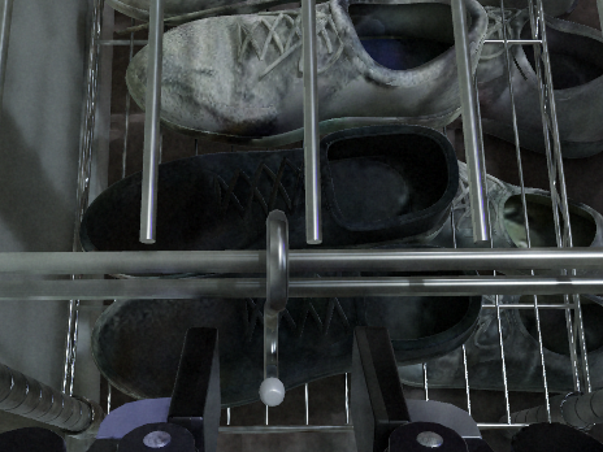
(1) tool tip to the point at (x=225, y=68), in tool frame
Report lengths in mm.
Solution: It needs 40mm to the left, 7mm up and 430mm forward.
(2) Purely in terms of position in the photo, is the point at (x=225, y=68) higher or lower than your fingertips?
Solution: In the photo, the point at (x=225, y=68) appears higher than the fingertips.
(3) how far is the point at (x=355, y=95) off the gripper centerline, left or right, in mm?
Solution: Just about 60mm to the right.
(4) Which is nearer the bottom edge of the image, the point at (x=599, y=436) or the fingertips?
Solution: The point at (x=599, y=436) is closer to the bottom edge than the fingertips.
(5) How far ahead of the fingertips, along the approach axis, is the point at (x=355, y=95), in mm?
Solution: 426mm from the fingertips.
